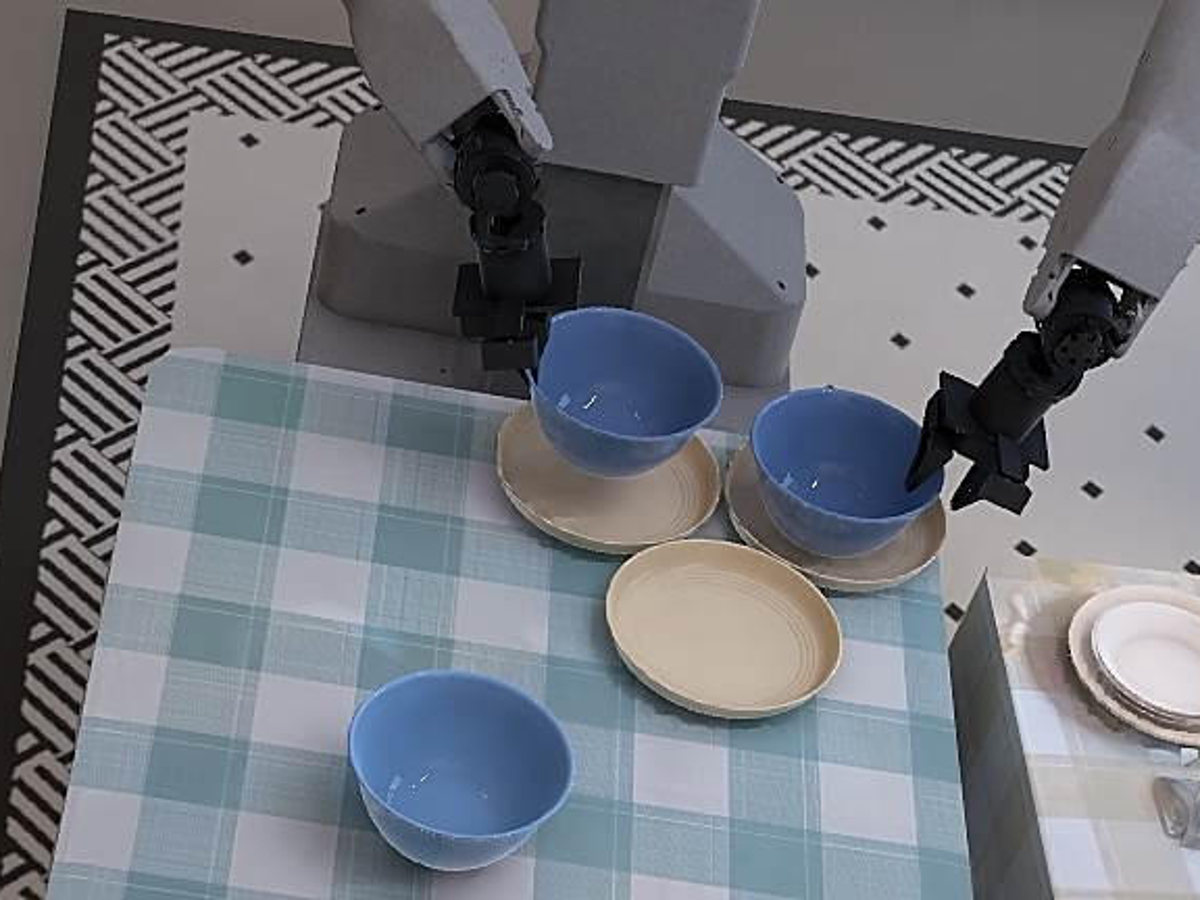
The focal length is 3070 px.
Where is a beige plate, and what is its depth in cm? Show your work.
Pixel: (711, 634)
Endpoints: (614, 575), (826, 681)
Apparent span = sqrt((826 - 614)^2 + (681 - 575)^2) = 237 px
Physical span: about 19.6 cm
Depth = focal length * physical span / apparent span = 3070 * 19.6 / 237 = 253.9 cm
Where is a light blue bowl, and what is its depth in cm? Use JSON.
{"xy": [478, 776], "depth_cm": 235.7}
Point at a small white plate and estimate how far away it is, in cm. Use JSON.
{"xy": [1169, 642], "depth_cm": 275.5}
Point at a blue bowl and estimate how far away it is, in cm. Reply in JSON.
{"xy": [598, 390], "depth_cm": 264.7}
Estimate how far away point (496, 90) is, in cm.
239.9
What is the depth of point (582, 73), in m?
2.679
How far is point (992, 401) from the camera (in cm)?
253.8
